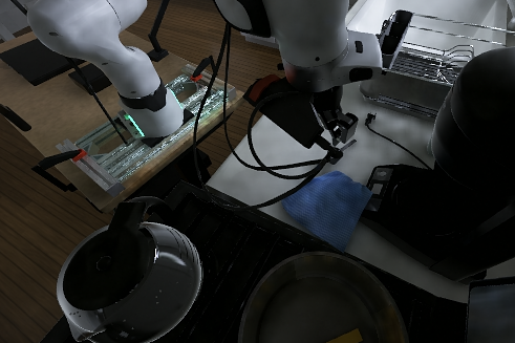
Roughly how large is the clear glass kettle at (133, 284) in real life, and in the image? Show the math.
True size ≈ 16.6 cm
Opposite edges: (86, 237), (175, 326)
Size in pixels = sqrt((175 - 86)^2 + (326 - 237)^2) = 126 px
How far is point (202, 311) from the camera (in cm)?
39.1
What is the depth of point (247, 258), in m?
0.47
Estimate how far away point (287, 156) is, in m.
0.61
